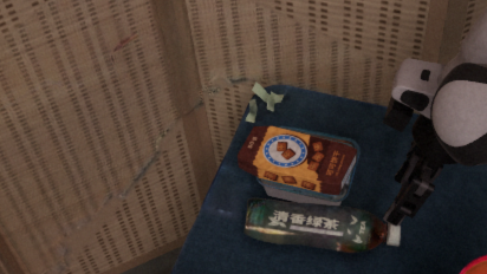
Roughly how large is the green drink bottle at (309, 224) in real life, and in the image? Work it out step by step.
Actual span ≈ 20.3 cm
Edges: (245, 217), (387, 234)
Apparent span = √((387 − 245)² + (234 − 217)²) = 143 px
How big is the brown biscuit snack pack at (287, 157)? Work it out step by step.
Actual span ≈ 16.5 cm
Edges: (242, 146), (350, 173)
Apparent span = √((350 − 242)² + (173 − 146)²) = 111 px
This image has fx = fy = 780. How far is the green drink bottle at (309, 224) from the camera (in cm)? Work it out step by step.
Depth = focal length × actual span ÷ apparent span = 780 × 20.3 ÷ 143 = 110.7 cm
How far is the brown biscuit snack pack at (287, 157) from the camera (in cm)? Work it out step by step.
Depth = focal length × actual span ÷ apparent span = 780 × 16.5 ÷ 111 = 115.9 cm
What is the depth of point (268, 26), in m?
1.424
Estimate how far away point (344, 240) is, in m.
1.107
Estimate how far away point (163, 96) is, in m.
1.609
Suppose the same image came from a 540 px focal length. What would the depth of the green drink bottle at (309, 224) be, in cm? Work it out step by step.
Depth = focal length × actual span ÷ apparent span = 540 × 20.3 ÷ 143 = 76.7 cm
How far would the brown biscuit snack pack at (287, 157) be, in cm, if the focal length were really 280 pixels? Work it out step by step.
Depth = focal length × actual span ÷ apparent span = 280 × 16.5 ÷ 111 = 41.6 cm
